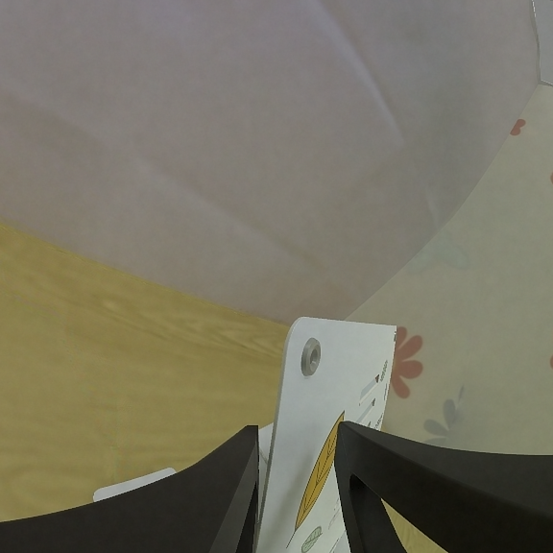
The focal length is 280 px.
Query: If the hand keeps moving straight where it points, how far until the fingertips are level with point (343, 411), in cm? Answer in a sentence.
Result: The fingertips would draw level with point (343, 411) after a forward move of 2.6 cm.
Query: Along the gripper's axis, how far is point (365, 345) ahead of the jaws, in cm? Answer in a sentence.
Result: The remaining forward travel before the fingers are even with point (365, 345) is 4.8 cm.
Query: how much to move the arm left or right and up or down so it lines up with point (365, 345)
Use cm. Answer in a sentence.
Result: To point right at point (365, 345), I need to shift 3.3 cm to the right and 1.2 cm up.
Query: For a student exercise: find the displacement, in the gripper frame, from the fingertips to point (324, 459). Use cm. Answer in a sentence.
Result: Measured from the fingertips in the gripper frame, point (324, 459) lies 1.1 cm to the right, 1.8 cm down and 1.4 cm forward.
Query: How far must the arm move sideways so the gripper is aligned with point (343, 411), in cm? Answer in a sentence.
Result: In the left-right direction, point (343, 411) is displaced from the claw by 1.9 cm to the right.
